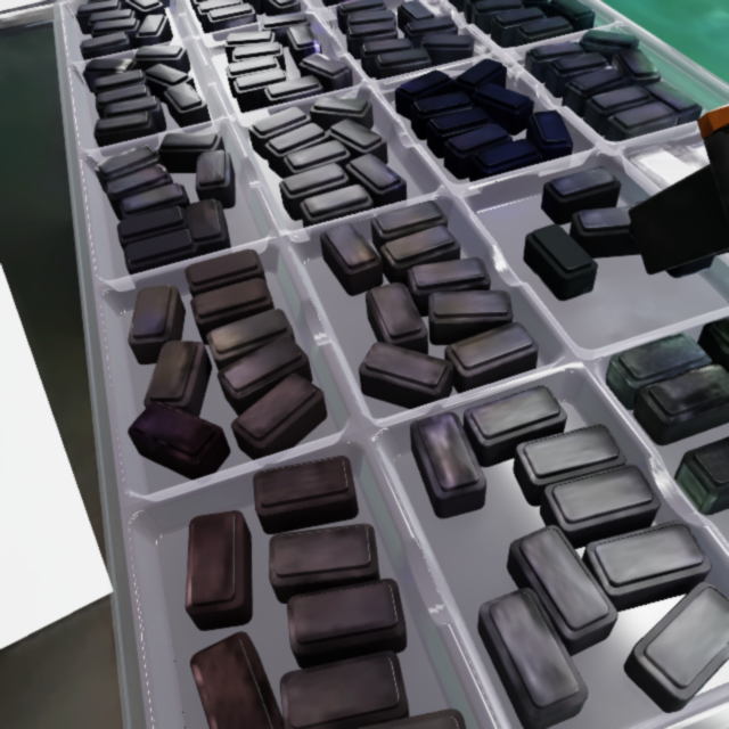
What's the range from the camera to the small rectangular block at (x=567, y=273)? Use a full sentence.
The distance from the camera to the small rectangular block at (x=567, y=273) is 23.7 cm.

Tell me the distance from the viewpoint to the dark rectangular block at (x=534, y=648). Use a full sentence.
Measured from the camera, the dark rectangular block at (x=534, y=648) is 15.5 cm away.

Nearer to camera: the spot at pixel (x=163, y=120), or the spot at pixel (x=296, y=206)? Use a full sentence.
Between the spot at pixel (x=296, y=206) and the spot at pixel (x=163, y=120), the nearer to the camera turns out to be the spot at pixel (x=296, y=206).

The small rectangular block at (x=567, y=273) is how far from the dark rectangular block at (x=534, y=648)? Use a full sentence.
The dark rectangular block at (x=534, y=648) and the small rectangular block at (x=567, y=273) are 12.8 cm apart.

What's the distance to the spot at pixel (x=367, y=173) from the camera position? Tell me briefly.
The spot at pixel (x=367, y=173) sits 28.3 cm from the camera.

